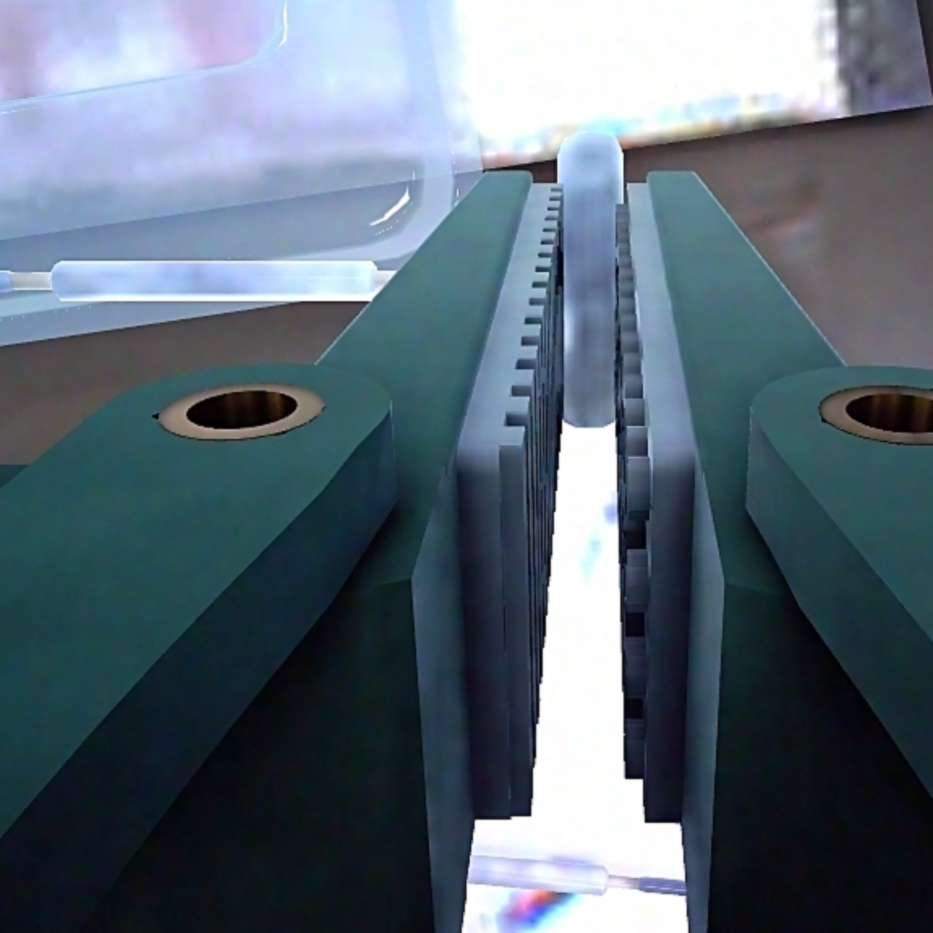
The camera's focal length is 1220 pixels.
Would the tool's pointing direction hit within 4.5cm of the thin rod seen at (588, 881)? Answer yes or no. no
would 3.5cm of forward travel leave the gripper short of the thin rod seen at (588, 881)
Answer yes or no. no
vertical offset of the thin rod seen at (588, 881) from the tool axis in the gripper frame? 8.7cm down
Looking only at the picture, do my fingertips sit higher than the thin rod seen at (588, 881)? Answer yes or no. yes
